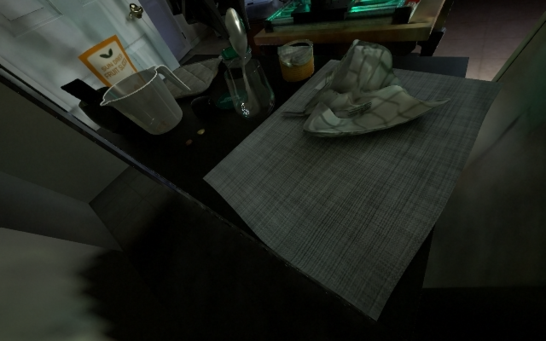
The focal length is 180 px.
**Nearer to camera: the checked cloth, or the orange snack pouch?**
checked cloth

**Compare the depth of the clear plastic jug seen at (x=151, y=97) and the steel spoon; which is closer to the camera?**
steel spoon

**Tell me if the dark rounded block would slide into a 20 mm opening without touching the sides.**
no

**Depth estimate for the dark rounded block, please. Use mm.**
436

